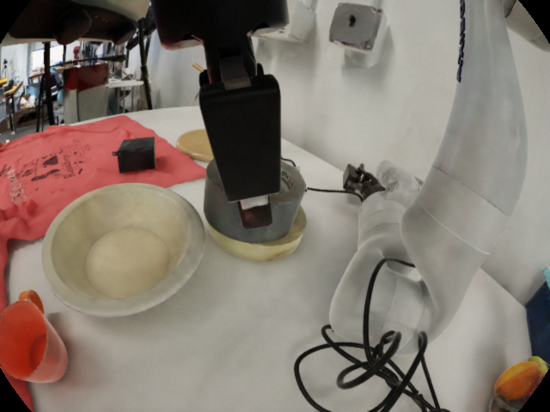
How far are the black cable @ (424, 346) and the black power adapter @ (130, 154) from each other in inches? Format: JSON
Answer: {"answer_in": 14.6}
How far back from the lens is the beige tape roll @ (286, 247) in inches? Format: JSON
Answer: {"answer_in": 8.8}
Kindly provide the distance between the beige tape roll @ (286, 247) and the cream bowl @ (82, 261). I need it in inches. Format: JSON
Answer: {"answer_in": 8.3}
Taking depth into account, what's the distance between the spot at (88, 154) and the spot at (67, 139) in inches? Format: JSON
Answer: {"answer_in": 5.1}
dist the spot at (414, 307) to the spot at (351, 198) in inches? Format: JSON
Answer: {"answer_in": 10.8}
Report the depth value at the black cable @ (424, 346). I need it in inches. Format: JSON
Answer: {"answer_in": 3.3}
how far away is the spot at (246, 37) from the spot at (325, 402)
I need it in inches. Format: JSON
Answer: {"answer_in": 9.1}
